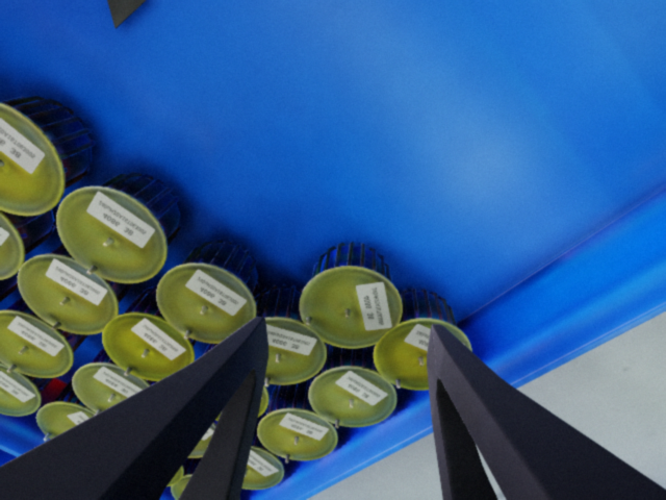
Looking at point (367,430) and point (539,123), what sits nearer the lens is point (539,123).
Along the camera's viewing axis, point (495,64) is 12 centimetres out.
Along the camera's viewing axis, the coil at (355,297) is 14 centimetres out.
From the look of it, point (206,333) is 15 centimetres from the camera.
Point (664,93) has a depth from the camera of 12 centimetres.
